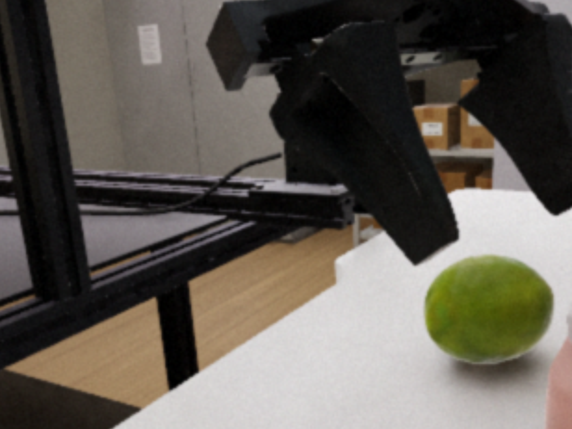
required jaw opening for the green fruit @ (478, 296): 7.7 centimetres
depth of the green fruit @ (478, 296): 33.5 centimetres
